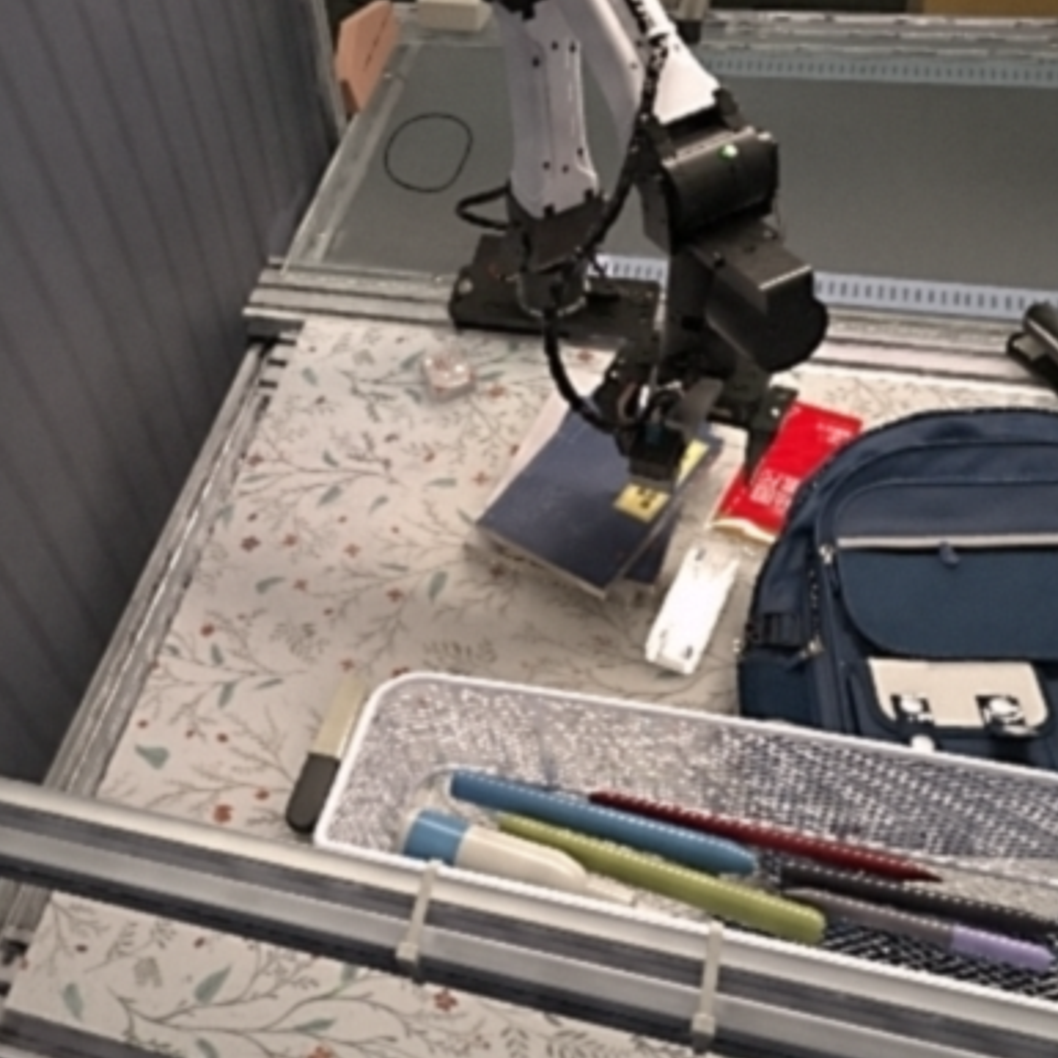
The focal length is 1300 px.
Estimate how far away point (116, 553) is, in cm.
115.9
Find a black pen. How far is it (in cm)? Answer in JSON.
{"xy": [820, 875], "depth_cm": 53.0}
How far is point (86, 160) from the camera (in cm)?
100.7
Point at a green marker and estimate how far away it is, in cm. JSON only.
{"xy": [652, 872], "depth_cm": 53.6}
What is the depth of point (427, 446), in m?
1.19
